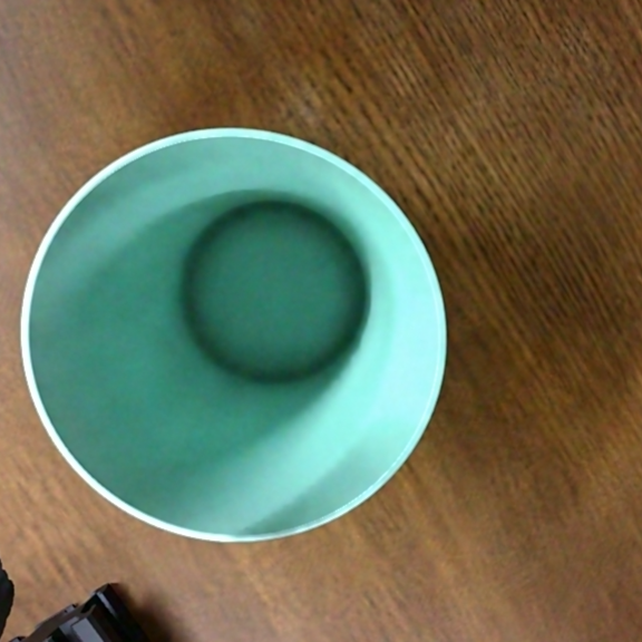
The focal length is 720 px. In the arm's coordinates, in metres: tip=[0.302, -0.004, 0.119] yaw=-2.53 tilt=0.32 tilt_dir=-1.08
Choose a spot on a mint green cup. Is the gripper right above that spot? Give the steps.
Mint green cup: at (178, 359)
Spot straight below the gripper: (338, 385)
Error right in the image ≈ -0.043 m
Error up in the image ≈ 0.006 m
Image right, in the arm's axes = (cos(yaw), sin(yaw)) = (cos(-2.53), sin(-2.53)) = (-0.819, -0.574)
Image up, in the arm's axes = (-sin(yaw), cos(yaw)) = (0.574, -0.819)
Move = error right × image right + error up × image up = -0.043 × (-0.819, -0.574) + 0.006 × (0.574, -0.819) = (0.039, 0.020) m
New position = tip + move = (0.302, -0.004) + (0.039, 0.020) = (0.341, 0.016) m
Distance to move = √(0.039² + 0.020²) = 0.044 m
Lined up (within 0.02 m)? 0.044 ≥ 0.02, so no
